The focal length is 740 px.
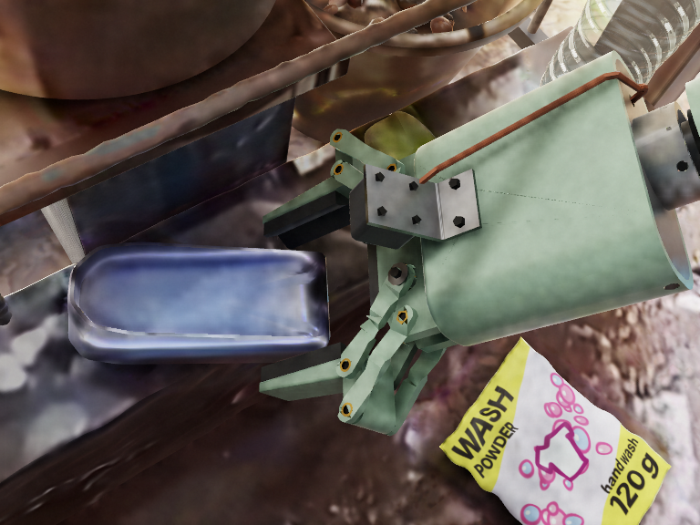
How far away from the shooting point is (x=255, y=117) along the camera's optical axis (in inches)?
16.05

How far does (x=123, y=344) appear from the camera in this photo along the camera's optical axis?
356mm

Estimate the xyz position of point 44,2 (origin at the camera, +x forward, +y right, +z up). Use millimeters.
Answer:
(258, -106, 90)

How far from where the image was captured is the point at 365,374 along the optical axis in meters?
0.31

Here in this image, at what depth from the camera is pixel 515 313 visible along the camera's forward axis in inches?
11.17

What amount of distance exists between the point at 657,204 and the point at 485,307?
7.2 cm

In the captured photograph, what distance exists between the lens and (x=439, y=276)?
0.30 meters

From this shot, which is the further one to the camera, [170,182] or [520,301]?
[170,182]

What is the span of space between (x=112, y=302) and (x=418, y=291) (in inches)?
6.09

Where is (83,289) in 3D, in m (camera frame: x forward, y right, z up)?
(0.364, -0.131, -0.013)

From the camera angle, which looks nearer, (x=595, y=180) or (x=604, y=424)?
(x=595, y=180)

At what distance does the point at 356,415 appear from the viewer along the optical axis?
30.9 centimetres

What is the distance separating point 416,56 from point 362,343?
0.22 m

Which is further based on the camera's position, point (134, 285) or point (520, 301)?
point (134, 285)

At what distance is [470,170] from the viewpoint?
11.94 inches

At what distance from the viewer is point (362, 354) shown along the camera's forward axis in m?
0.32

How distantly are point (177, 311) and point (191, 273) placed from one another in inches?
0.86
